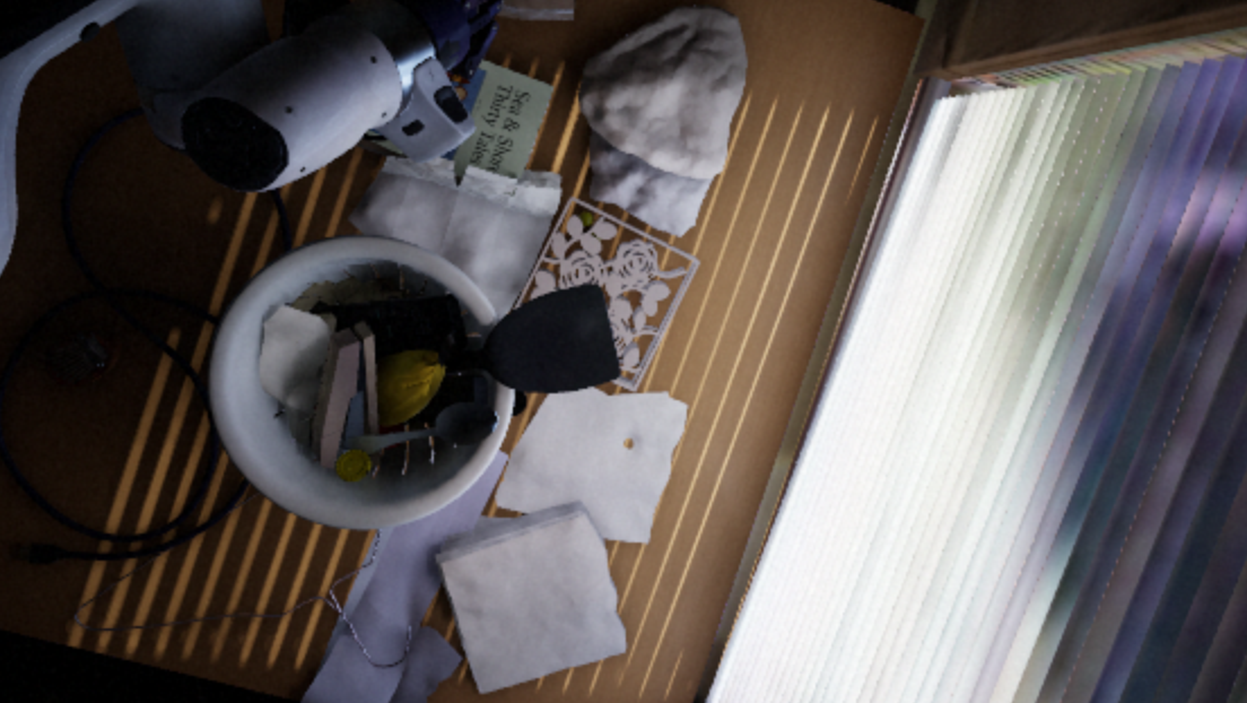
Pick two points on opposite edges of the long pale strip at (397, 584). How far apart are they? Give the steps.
Physical size ≈ 8.2 cm
Edge pixels: (361, 567), (431, 601)
Size in the image = √((431 - 361)² + (601 - 567)²) = 78 px
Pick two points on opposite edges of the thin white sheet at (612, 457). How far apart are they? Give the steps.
Physical size ≈ 16.1 cm
Edge pixels: (524, 431), (668, 474)
Size in the image = √((668 - 524)² + (474 - 431)²) = 150 px
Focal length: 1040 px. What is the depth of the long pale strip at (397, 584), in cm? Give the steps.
Depth = focal length · physical size / size in the image = 1040 · 8.2 / 78 = 109.3 cm
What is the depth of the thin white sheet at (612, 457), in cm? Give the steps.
Depth = focal length · physical size / size in the image = 1040 · 16.1 / 150 = 111.6 cm
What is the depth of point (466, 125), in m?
0.803
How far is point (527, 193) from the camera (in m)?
1.040
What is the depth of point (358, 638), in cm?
109.9
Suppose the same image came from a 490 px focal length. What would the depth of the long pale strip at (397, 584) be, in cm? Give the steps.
Depth = focal length · physical size / size in the image = 490 · 8.2 / 78 = 51.5 cm
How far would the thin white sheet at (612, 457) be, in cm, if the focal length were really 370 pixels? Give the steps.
Depth = focal length · physical size / size in the image = 370 · 16.1 / 150 = 39.7 cm
